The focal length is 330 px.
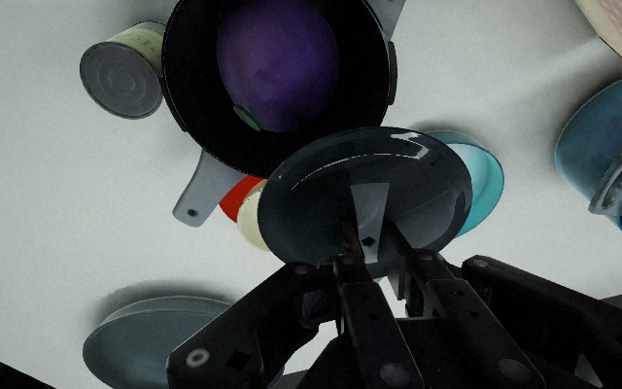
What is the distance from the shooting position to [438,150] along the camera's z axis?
0.146m

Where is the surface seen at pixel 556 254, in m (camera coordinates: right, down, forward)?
(0.283, 0.069, 0.381)

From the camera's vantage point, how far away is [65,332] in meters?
0.438

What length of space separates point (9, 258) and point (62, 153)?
16.7cm

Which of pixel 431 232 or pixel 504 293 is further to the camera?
pixel 431 232

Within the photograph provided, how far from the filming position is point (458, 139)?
258 mm

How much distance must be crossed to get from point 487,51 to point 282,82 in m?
0.167

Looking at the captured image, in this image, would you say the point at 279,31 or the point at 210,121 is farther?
the point at 210,121

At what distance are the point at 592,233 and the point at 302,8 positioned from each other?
0.392 meters

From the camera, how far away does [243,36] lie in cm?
16.4

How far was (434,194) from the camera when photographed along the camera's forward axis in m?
0.159

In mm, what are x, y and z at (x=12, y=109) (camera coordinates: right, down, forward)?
(-230, -65, 255)

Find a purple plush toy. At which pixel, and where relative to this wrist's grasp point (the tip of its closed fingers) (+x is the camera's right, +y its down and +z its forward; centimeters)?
(290,74), offset (-3.9, -8.5, 0.0)

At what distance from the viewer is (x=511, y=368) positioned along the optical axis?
0.070 metres

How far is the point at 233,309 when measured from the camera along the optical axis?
0.320 ft

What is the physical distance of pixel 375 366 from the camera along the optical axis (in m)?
0.072

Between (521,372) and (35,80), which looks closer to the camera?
(521,372)

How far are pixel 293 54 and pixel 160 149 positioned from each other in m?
0.167
